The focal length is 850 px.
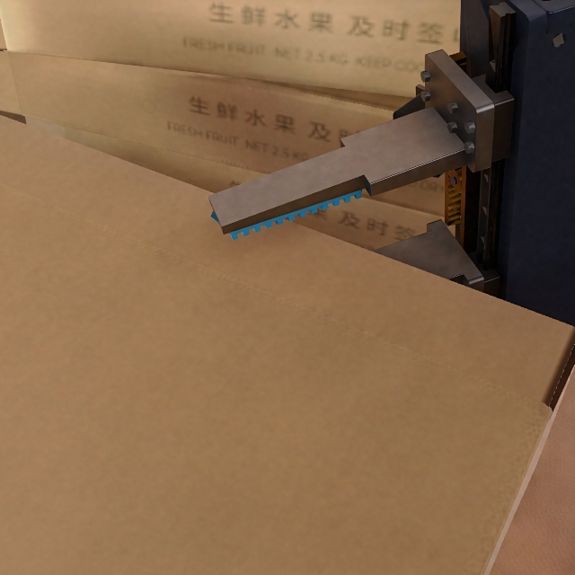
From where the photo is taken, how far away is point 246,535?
228 mm

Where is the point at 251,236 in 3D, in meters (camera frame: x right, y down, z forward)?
(-0.014, -0.019, 0.317)

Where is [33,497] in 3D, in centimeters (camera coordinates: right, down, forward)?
(-7.0, 5.8, 23.5)

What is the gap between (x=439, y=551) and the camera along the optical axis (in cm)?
22.7

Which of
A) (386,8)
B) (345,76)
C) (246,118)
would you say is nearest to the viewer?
(386,8)

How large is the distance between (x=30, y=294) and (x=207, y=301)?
0.06 meters

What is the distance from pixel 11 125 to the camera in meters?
0.37

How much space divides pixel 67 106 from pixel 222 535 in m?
0.48

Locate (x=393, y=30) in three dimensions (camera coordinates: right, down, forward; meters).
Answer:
(0.064, -0.156, 0.516)

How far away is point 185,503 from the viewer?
235 mm

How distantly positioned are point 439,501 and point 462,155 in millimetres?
113

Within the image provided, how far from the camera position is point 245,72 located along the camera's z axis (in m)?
0.56

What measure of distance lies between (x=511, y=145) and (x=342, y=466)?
119 millimetres

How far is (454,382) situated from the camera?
0.27 meters

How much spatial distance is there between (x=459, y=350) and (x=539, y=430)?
37mm

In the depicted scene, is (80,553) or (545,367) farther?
(545,367)

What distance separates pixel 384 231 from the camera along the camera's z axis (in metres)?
0.61

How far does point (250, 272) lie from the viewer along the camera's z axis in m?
0.30

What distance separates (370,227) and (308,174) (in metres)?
0.33

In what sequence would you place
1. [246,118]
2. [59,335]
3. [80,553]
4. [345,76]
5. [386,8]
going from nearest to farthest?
[80,553]
[59,335]
[386,8]
[345,76]
[246,118]

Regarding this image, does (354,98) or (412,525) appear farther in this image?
(354,98)

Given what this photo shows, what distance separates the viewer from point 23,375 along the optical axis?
267 millimetres

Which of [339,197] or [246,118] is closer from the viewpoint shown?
[339,197]
